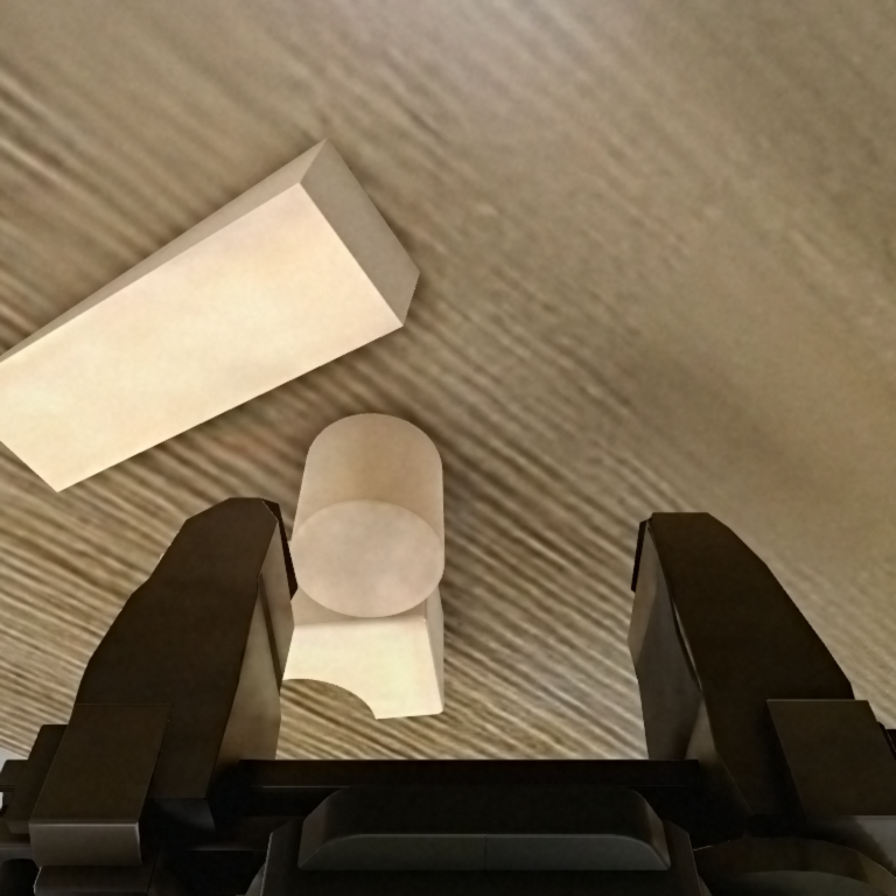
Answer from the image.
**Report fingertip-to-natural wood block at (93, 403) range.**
8.4 cm

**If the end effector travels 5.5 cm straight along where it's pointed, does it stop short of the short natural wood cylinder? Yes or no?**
No

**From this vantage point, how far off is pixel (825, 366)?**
17.8 cm

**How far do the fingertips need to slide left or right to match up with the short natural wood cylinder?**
1.2 cm left

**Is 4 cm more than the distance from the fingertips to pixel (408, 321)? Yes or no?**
No

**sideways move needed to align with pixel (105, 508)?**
7.7 cm left

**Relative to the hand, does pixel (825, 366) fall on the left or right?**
Right

